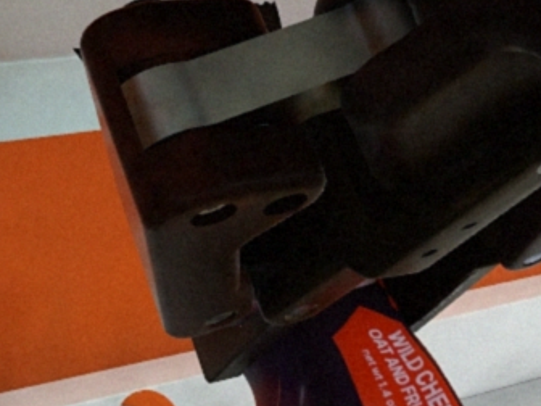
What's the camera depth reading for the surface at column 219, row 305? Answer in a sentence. The surface at column 219, row 305 sits 20.1 centimetres from the camera.
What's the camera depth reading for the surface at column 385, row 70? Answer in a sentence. The surface at column 385, row 70 sits 16.2 centimetres from the camera.
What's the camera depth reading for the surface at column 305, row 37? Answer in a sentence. The surface at column 305, row 37 sits 16.8 centimetres from the camera.
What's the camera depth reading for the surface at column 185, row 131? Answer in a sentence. The surface at column 185, row 131 sits 16.2 centimetres from the camera.
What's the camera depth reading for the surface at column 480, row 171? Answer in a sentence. The surface at column 480, row 171 sits 18.3 centimetres from the camera.
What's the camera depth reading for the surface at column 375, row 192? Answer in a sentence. The surface at column 375, row 192 sits 20.4 centimetres from the camera.
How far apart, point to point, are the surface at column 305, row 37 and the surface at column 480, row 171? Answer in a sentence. The segment joining the surface at column 305, row 37 and the surface at column 480, row 171 has a length of 3.2 centimetres.
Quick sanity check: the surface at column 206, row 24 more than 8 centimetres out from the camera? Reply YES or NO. YES
